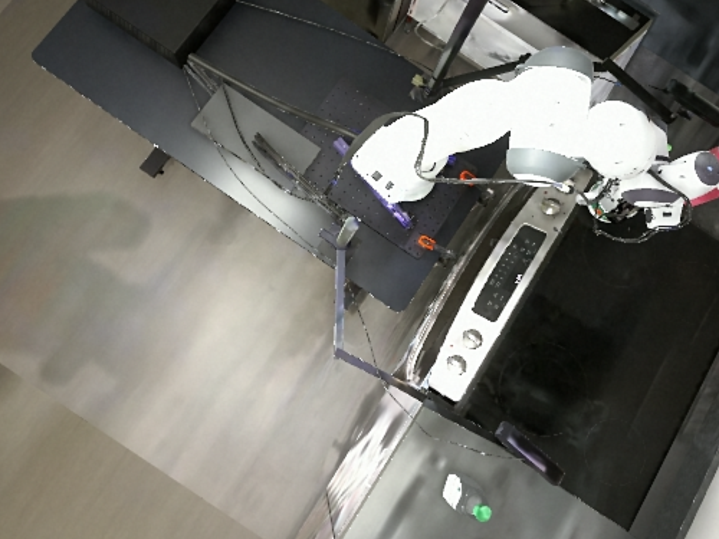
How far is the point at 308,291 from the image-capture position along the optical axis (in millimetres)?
2446

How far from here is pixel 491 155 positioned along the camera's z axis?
65.02 inches

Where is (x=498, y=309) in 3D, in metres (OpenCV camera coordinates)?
(0.364, 0.104, 1.582)

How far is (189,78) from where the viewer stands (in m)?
1.588

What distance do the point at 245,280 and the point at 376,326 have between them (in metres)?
0.561

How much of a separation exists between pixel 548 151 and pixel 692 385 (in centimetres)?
103.0

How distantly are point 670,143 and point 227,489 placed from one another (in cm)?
193.4

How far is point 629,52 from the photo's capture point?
6.290ft

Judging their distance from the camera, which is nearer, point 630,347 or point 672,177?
point 672,177

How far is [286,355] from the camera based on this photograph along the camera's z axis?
2.407 meters

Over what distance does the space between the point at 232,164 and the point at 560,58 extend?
936mm

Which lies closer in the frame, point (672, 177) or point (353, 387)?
point (672, 177)

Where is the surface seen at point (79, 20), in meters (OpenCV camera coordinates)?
(-0.746, -0.664, 1.576)

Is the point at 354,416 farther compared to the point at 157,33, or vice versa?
the point at 354,416

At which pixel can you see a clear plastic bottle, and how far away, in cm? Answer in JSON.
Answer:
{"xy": [462, 489], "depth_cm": 137.5}

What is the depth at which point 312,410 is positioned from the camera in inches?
94.13

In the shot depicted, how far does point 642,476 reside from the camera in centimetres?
154.5

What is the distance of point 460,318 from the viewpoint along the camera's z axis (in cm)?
159.5
